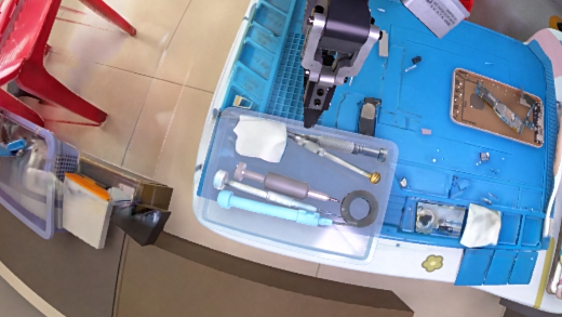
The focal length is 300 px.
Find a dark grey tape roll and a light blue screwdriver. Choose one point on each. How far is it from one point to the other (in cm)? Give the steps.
Dark grey tape roll: at (346, 201), depth ≈ 28.5 cm
Light blue screwdriver: at (278, 211), depth ≈ 27.7 cm
Gap across the image ≈ 6.7 cm
Depth gap = 28.5 - 27.7 = 0.8 cm
Distance = sqrt(gap across the image^2 + depth gap^2) = sqrt(6.7^2 + 0.8^2) = 6.7 cm
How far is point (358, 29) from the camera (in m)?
0.150
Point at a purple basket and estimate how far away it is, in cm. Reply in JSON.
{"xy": [14, 172], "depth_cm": 47.5}
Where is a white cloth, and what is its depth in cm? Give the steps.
Pixel: (255, 133)
Edges: (235, 133), (287, 145)
Size in the image = sqrt((287 - 235)^2 + (145 - 133)^2) = 53 px
Physical size ≈ 5.7 cm
Distance = focal length * physical size / size in the image = 300 * 5.7 / 53 = 32.3 cm
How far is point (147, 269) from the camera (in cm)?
52.2
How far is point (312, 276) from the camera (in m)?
0.682
